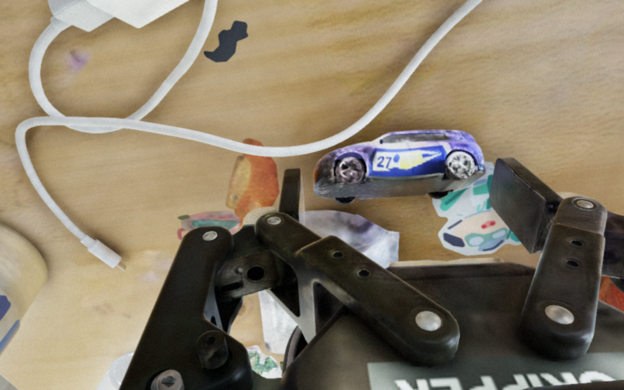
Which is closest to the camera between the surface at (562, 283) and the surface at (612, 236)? The surface at (562, 283)
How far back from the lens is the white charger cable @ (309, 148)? 14.5 cm
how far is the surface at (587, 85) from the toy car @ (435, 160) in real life 7.3 cm
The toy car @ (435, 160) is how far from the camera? 14.7 cm
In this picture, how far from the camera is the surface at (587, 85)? 15.7 cm
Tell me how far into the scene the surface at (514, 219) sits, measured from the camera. 14.4 cm
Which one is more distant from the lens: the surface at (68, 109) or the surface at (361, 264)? The surface at (68, 109)
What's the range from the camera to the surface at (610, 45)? 14.8 cm
